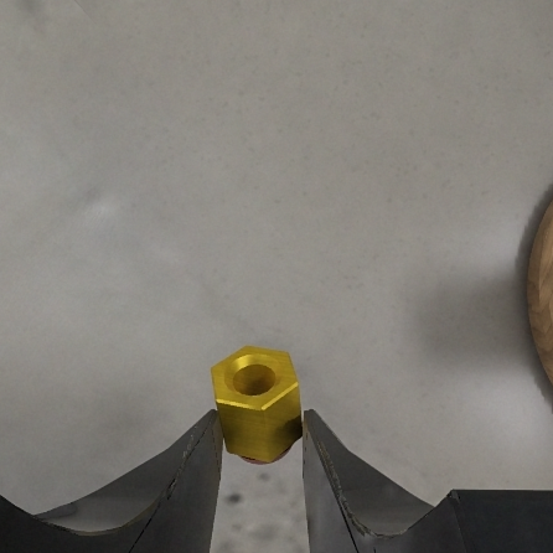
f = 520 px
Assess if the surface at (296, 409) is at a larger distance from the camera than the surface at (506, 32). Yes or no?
no
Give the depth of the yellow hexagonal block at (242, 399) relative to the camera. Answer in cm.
12.9
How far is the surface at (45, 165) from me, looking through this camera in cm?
28.0
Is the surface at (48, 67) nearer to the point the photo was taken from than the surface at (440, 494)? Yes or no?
no
